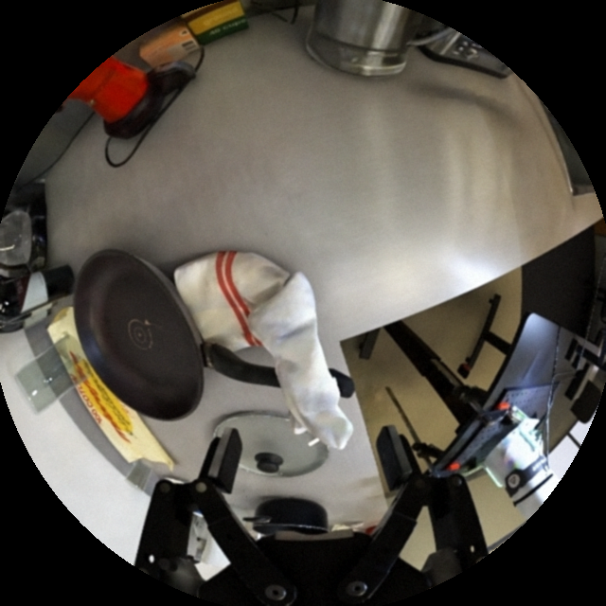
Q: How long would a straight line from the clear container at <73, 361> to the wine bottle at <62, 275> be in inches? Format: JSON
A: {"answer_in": 7.5}
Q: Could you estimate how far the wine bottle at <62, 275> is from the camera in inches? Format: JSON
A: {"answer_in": 9.6}
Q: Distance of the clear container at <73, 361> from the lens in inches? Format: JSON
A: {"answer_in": 10.7}
